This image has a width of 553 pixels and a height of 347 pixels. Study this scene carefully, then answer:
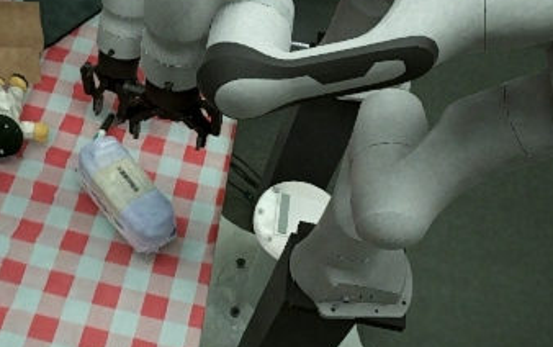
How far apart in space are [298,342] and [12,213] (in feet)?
1.952

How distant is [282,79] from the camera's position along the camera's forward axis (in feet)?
2.644

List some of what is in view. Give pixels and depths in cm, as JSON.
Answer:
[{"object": "plush doll", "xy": [4, 121], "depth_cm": 131.6}]

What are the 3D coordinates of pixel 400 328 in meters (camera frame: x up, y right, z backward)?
(-0.269, 0.214, -1.338)

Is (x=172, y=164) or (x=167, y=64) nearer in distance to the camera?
(x=167, y=64)

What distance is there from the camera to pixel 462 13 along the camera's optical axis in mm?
794

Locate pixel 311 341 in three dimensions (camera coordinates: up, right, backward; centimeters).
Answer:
(-32.2, 6.7, -146.4)

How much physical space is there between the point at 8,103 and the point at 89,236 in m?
0.295

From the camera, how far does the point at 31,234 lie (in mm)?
1292

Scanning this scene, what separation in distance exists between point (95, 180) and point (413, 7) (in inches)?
26.44

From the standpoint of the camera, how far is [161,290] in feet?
4.230

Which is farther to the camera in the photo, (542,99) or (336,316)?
(336,316)

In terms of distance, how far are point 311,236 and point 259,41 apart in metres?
0.537

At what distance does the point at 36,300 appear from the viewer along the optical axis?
4.033ft

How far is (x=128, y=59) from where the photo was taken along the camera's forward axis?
1.306 metres

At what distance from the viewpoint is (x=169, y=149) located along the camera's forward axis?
4.766ft

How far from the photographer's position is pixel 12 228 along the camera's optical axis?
1292 millimetres

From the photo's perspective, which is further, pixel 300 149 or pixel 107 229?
pixel 300 149
